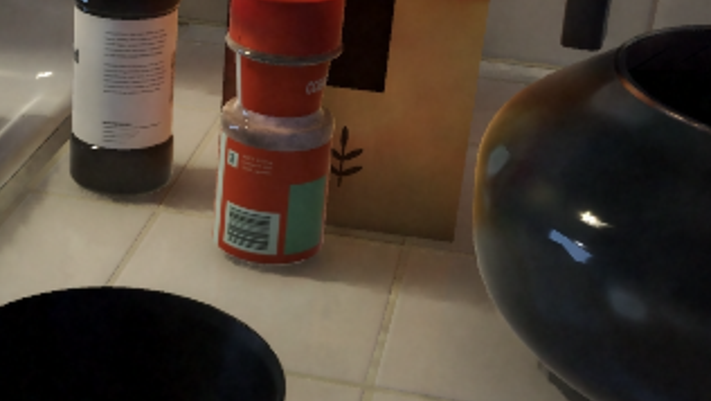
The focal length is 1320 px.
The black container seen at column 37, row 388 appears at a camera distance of 39.6 cm.
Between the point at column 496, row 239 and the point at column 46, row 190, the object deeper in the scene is the point at column 46, row 190.
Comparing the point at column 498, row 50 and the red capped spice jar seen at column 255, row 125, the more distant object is the point at column 498, row 50.
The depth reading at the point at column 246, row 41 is 48.6 cm.
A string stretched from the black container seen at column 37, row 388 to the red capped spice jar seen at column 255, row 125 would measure 14.8 cm.
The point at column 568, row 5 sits 49.8 cm from the camera.
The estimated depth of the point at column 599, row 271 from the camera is 40.8 cm.
